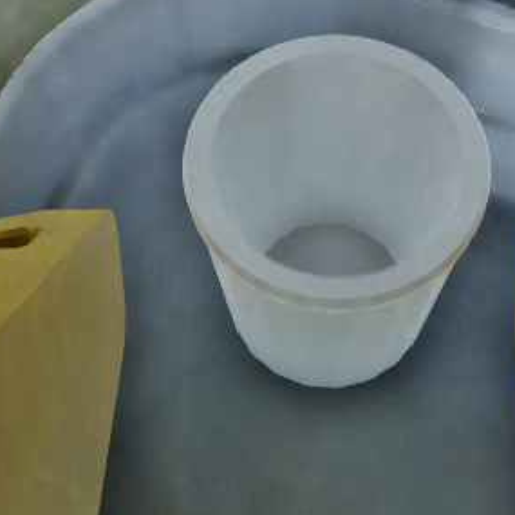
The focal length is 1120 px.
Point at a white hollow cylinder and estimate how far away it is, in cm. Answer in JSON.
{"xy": [306, 241], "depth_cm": 11.7}
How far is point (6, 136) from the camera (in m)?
0.101
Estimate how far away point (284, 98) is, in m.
0.098
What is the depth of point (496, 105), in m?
0.113
